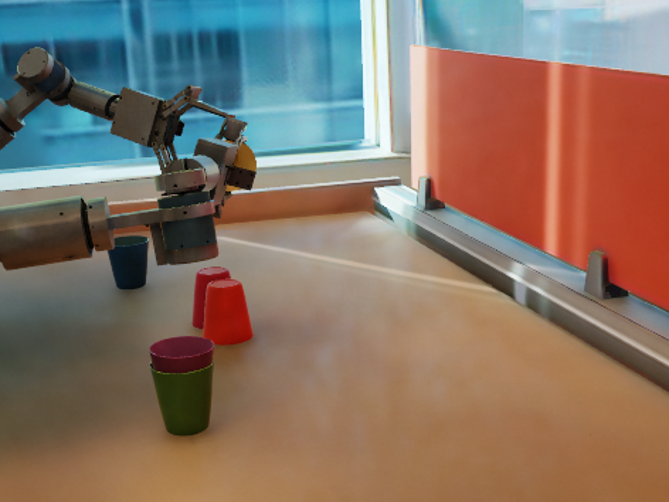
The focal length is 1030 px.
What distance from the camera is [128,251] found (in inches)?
71.54

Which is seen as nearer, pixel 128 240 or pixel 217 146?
pixel 217 146

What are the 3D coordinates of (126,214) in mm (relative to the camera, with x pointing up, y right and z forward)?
(40, -232, 1148)

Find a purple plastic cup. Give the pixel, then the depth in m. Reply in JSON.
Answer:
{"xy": [179, 360], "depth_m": 1.191}

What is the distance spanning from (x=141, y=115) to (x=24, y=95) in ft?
0.74

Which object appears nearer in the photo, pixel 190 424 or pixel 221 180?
pixel 190 424

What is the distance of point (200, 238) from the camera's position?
1.15m

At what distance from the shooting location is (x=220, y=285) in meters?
1.54

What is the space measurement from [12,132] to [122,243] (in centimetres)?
27.7

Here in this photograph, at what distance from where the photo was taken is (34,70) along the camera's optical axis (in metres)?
1.71

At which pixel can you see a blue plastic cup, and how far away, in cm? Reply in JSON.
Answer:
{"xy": [126, 275], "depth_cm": 183.4}

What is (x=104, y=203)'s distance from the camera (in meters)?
1.15

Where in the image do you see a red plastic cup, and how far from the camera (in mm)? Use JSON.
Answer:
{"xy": [231, 321], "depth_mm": 1533}

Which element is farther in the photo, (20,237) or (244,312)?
(244,312)

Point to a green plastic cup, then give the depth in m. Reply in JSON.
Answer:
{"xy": [182, 404], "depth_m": 1.209}

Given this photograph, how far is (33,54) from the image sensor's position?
1723mm

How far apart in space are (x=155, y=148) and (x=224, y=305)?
327 mm

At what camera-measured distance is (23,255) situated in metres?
1.13

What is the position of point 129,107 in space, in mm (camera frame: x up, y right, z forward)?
(239, -342, 1710)

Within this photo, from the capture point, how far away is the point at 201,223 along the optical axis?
45.46 inches

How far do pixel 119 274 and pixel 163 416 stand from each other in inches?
25.65
